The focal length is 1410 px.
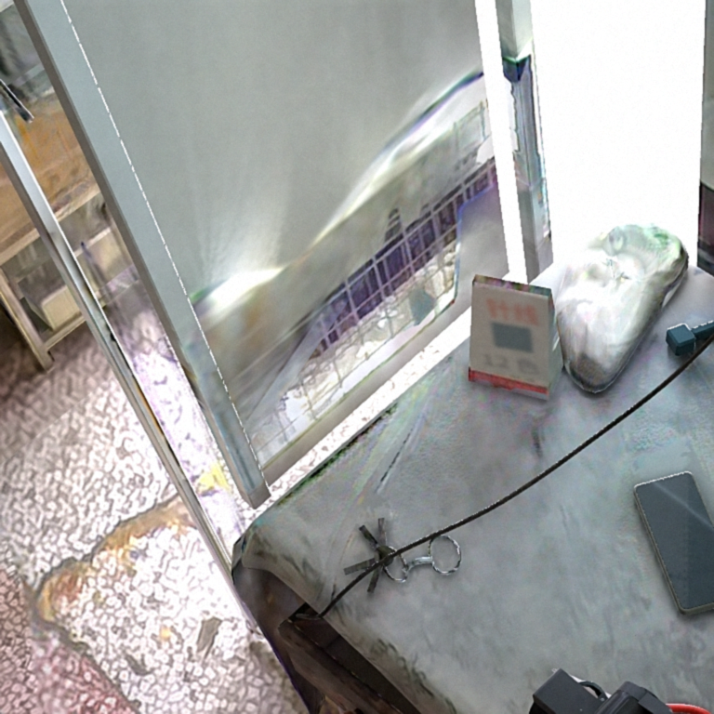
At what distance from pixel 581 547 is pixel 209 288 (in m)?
0.539

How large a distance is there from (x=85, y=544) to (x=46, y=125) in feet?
2.758

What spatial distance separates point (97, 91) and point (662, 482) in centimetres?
83.2

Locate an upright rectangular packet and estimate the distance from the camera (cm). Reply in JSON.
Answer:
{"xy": [522, 356], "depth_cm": 179.3}

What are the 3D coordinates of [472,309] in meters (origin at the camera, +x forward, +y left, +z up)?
(1.782, -0.146, 0.061)

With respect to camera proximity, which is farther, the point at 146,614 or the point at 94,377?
the point at 94,377

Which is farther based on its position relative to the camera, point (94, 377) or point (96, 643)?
point (94, 377)

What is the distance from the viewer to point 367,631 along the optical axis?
1.671 metres

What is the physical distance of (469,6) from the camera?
1649mm

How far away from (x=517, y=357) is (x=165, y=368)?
4.683ft

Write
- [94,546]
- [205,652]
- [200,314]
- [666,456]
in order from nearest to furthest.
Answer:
[200,314] → [666,456] → [205,652] → [94,546]

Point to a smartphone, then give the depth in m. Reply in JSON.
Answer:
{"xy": [679, 557], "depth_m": 1.642}

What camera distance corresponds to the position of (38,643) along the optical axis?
2.730m

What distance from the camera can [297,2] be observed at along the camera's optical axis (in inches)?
57.17

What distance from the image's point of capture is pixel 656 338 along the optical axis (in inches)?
72.69

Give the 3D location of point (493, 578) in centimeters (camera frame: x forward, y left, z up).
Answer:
(168.1, -16.3, -26.5)

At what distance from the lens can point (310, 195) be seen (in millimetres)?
1636

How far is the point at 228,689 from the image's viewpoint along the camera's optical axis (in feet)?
8.537

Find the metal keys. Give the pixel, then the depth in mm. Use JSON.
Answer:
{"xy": [456, 568], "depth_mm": 1693}

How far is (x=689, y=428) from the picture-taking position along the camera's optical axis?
1758 mm
